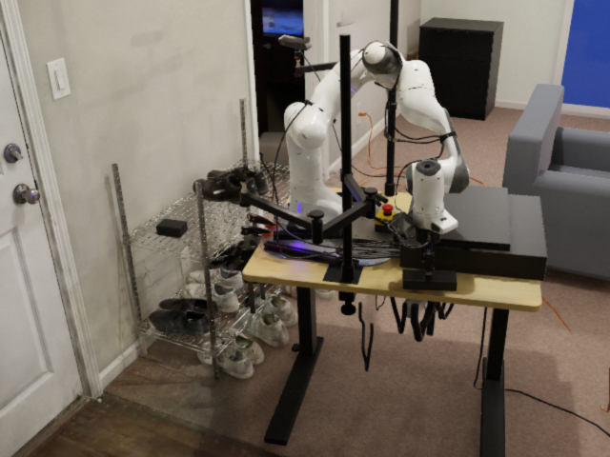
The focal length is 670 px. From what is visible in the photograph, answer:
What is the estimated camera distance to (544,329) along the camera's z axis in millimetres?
2993

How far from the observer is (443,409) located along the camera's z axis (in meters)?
2.56

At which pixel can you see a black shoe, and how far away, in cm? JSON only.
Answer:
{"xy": [179, 320], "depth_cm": 275.5}

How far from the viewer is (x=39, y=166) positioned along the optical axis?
219.7 cm

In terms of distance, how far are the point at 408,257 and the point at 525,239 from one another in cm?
36.4

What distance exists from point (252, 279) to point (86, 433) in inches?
38.61

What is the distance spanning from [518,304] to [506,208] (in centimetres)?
40.7

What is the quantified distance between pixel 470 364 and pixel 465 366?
0.03 m

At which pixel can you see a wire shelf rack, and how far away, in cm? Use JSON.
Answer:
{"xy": [202, 219], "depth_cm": 239.2}

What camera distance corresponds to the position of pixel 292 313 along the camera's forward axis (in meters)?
3.04

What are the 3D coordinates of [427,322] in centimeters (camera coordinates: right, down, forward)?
(38.4, 29.5, 210.0)

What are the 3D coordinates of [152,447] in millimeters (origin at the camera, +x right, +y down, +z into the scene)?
(-554, 800, 2436)

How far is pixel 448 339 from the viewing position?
2.95 m

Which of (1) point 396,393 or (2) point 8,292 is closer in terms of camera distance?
(2) point 8,292

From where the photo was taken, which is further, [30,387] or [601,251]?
[601,251]

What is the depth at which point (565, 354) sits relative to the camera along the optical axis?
2838 millimetres

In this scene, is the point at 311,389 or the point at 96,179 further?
the point at 311,389

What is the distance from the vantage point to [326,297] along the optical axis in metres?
3.24

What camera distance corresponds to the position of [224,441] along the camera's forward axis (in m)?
2.46
